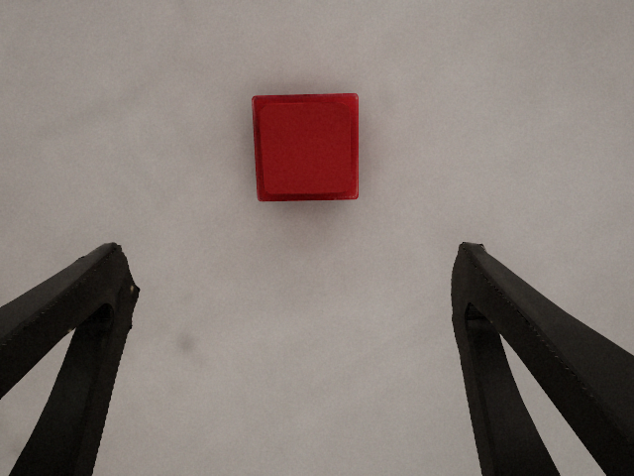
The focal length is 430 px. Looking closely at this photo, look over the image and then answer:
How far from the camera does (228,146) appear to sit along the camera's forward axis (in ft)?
0.54

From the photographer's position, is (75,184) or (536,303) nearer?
(536,303)

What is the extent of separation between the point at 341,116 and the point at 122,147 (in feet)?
0.30

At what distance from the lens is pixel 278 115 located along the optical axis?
0.402ft

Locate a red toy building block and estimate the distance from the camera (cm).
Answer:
[300,143], 12.4 cm

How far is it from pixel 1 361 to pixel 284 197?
84mm

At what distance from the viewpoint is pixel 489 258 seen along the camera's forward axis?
9.2cm

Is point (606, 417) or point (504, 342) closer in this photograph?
point (606, 417)

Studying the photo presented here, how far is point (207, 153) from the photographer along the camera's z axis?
0.17m

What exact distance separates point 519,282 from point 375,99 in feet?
0.33

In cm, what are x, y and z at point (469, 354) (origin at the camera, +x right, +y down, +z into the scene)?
(3.3, 2.5, 9.3)

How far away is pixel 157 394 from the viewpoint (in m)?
0.19

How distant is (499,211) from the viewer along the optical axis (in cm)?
17.0

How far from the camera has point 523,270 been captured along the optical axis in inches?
6.92

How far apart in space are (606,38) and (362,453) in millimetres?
196

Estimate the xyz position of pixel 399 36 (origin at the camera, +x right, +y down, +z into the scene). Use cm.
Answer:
(3.0, -7.3, 15.5)

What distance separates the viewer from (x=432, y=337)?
18.3 cm

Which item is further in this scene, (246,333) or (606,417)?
(246,333)
